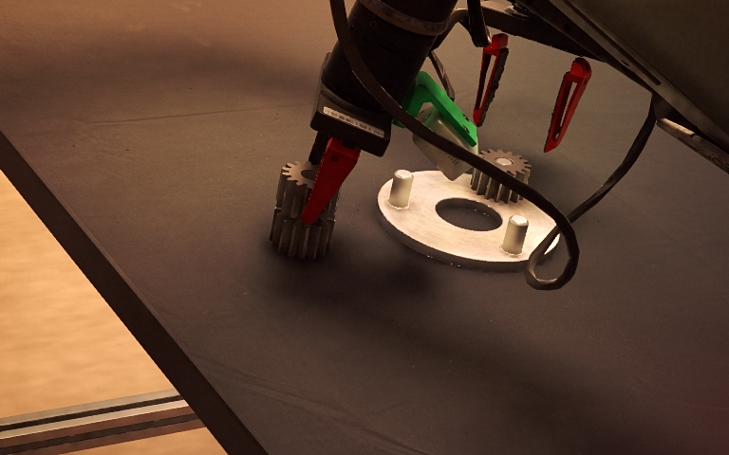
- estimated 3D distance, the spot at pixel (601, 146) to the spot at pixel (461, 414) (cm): 46.1
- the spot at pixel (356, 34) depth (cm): 109.0
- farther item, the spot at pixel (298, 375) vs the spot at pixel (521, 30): spot at pixel (521, 30)
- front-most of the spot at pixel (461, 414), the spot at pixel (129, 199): spot at pixel (461, 414)
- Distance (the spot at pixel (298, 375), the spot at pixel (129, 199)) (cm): 23.0
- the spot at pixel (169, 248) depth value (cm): 114.8
